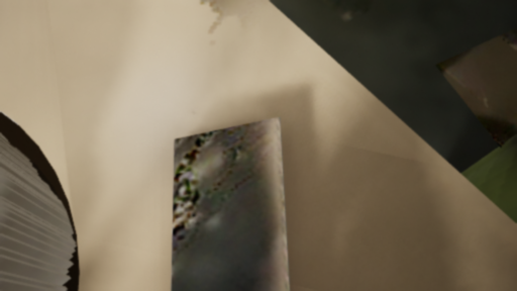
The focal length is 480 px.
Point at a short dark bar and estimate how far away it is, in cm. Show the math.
Pixel: (233, 230)
Edges: (172, 204), (284, 204)
Apparent size = 284 - 172 = 112 px
True size: about 2.4 cm
Distance = focal length * true size / apparent size = 480 * 2.4 / 112 = 10.3 cm
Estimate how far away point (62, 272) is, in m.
0.132
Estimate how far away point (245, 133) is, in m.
0.108
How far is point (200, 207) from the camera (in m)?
0.102
